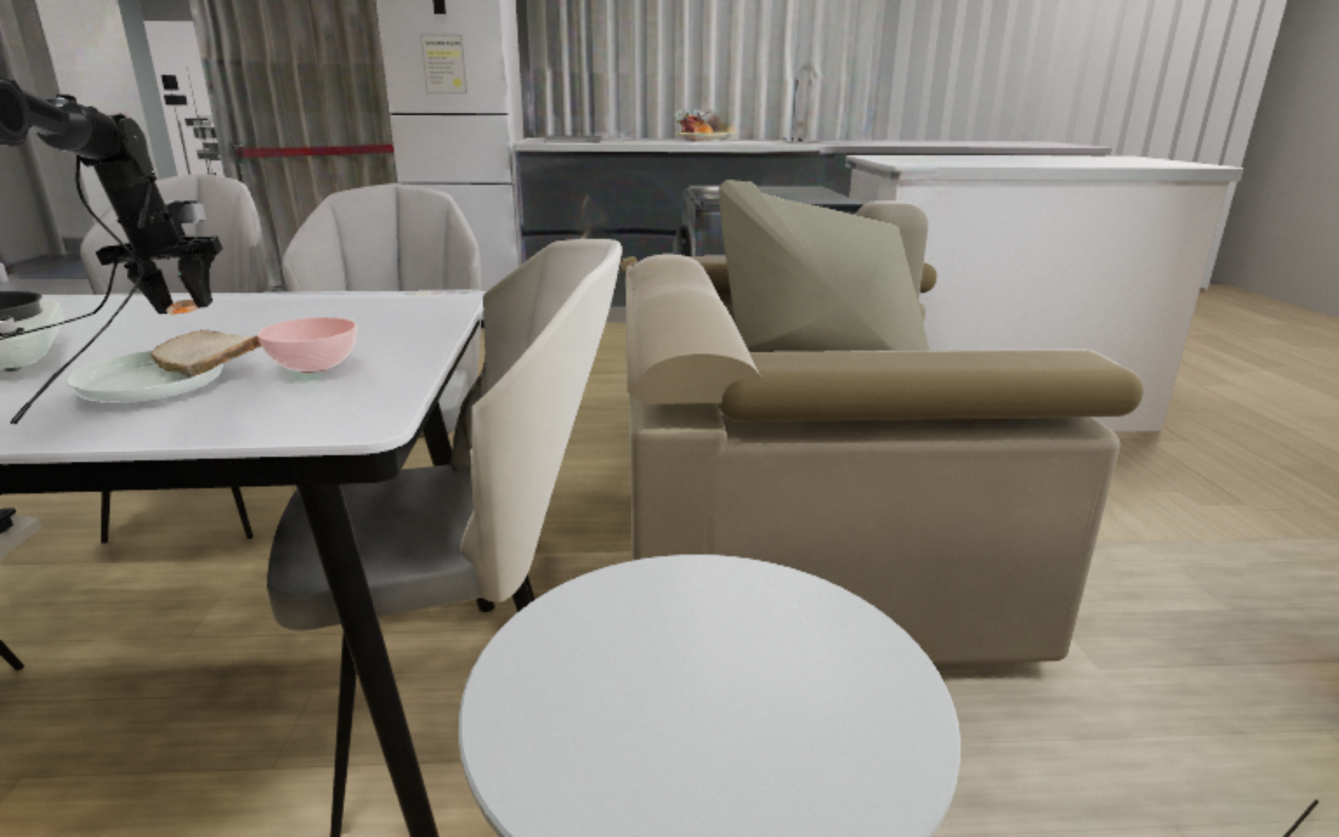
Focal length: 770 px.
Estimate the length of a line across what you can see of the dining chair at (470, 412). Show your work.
Actual span ≈ 59.5 cm
Opposite edges: (420, 610), (506, 275)
Span in pixels = sqrt((506 - 420)^2 + (610 - 275)^2) = 346 px
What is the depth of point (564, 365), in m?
1.076
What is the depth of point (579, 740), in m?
0.671
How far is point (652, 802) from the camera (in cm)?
61.1
